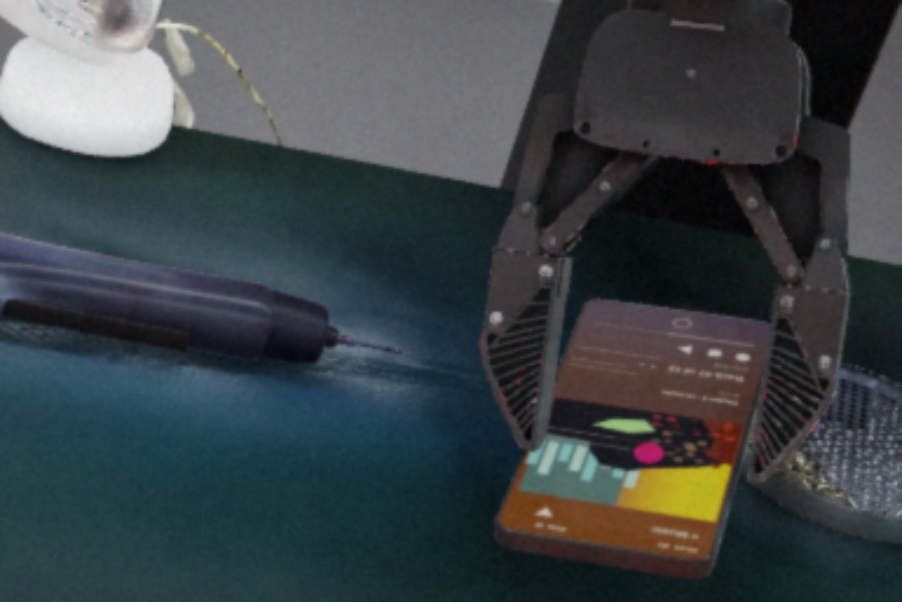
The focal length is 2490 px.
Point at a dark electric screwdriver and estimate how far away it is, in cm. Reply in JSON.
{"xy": [83, 284], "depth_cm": 98.3}
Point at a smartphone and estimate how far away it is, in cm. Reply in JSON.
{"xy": [633, 375], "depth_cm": 94.3}
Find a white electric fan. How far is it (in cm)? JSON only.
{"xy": [73, 80], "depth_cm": 113.8}
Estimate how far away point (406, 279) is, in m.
1.105
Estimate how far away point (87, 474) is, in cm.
93.2
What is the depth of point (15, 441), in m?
0.937
